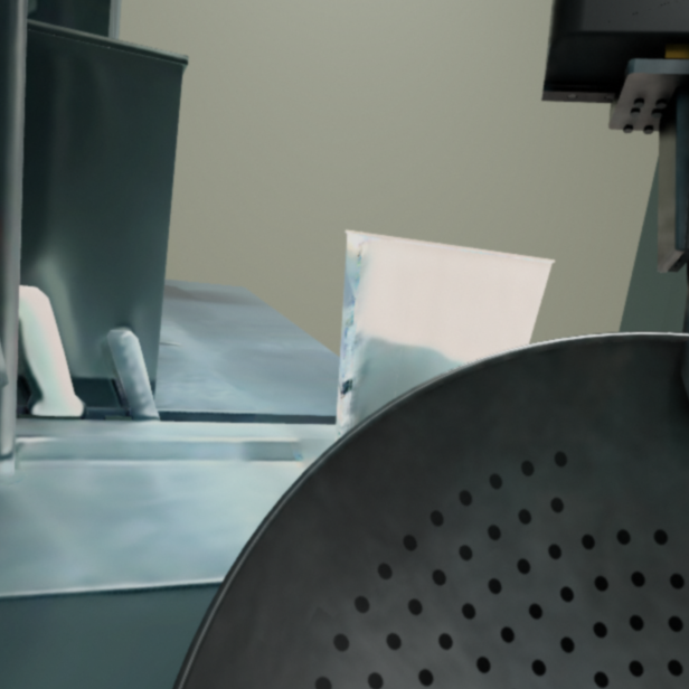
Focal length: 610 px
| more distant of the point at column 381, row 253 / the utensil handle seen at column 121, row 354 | The utensil handle seen at column 121, row 354 |
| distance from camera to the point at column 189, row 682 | 161 mm |
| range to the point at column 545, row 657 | 202 mm |
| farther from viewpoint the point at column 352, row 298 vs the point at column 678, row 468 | The point at column 352, row 298 |
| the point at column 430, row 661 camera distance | 195 mm |
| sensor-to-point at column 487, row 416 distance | 218 mm |
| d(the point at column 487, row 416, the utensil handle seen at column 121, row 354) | 476 mm |
